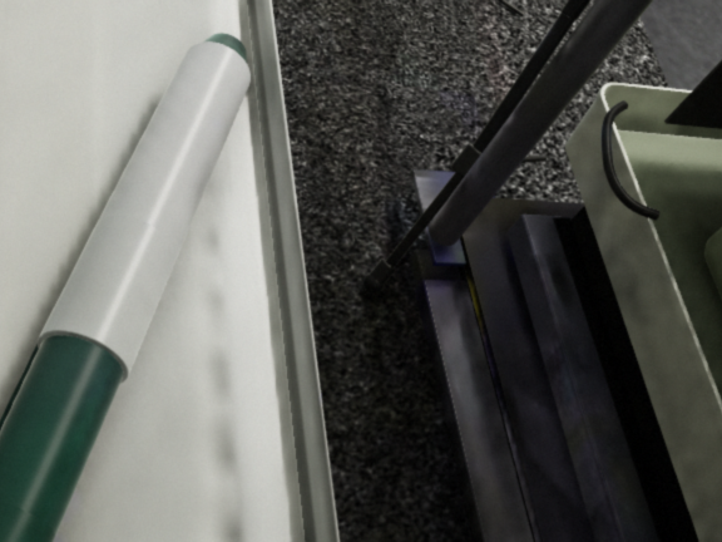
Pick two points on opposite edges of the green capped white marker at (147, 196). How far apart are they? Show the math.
Physical size ≈ 1.8 cm
Edges: (117, 183), (194, 217)
Apparent size = √((194 − 117)² + (217 − 183)²) = 84 px
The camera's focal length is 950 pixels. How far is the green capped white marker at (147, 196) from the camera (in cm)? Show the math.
Depth = focal length × physical size ÷ apparent size = 950 × 1.8 ÷ 84 = 20.4 cm
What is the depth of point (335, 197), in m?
1.12
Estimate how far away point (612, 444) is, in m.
0.92
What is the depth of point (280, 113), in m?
0.24
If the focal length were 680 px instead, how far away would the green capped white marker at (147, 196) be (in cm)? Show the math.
Depth = focal length × physical size ÷ apparent size = 680 × 1.8 ÷ 84 = 14.6 cm
